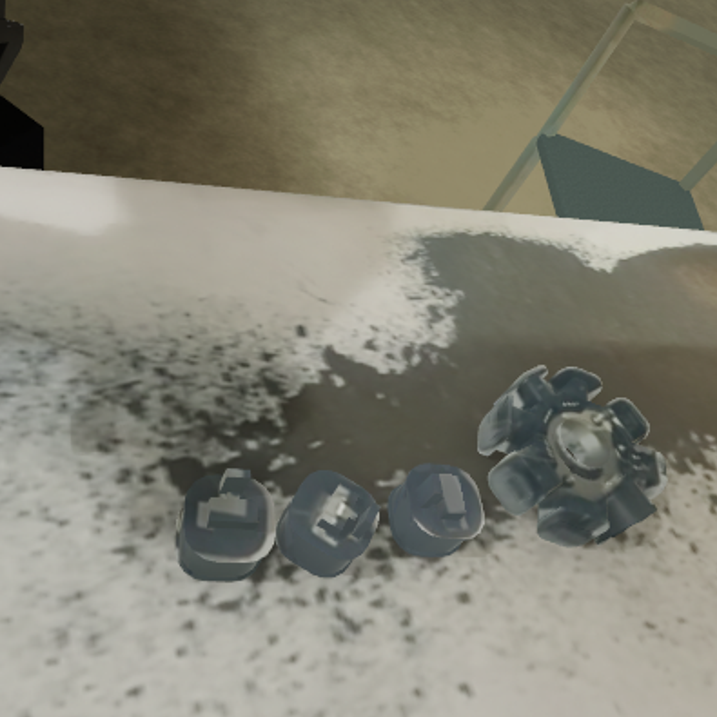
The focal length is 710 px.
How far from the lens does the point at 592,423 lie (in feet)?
1.04

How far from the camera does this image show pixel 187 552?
22.9 centimetres

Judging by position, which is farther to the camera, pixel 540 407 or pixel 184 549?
pixel 540 407

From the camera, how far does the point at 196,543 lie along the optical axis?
0.22 m

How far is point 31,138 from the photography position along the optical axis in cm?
106.7

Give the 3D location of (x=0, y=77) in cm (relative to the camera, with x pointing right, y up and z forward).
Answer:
(-9.2, 7.2, 18.3)

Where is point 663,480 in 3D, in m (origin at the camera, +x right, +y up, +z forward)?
(0.132, -0.054, 0.308)

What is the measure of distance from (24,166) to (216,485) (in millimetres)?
962

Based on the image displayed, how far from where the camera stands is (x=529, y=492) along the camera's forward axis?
11.35 inches

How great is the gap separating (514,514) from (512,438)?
0.03 metres

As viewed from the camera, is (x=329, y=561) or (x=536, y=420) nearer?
(x=329, y=561)

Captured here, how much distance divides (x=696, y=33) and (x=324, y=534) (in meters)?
0.97

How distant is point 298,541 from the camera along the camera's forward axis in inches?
9.57

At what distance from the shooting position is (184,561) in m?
0.23

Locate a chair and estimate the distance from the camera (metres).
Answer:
(583, 189), 1.031 metres

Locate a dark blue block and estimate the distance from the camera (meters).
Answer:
(215, 550), 0.224 meters

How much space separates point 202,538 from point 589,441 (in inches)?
7.23

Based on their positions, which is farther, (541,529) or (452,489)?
(541,529)

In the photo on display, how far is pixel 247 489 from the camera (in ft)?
0.79

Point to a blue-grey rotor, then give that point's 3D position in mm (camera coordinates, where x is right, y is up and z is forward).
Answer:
(601,510), at (98, -62, 286)
